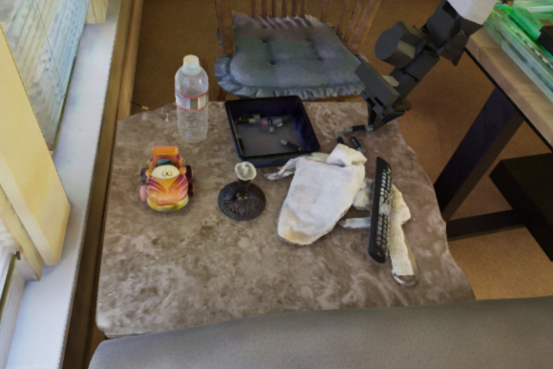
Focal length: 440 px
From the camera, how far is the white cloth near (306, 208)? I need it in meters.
0.828 m

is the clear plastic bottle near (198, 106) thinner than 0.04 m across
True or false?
false

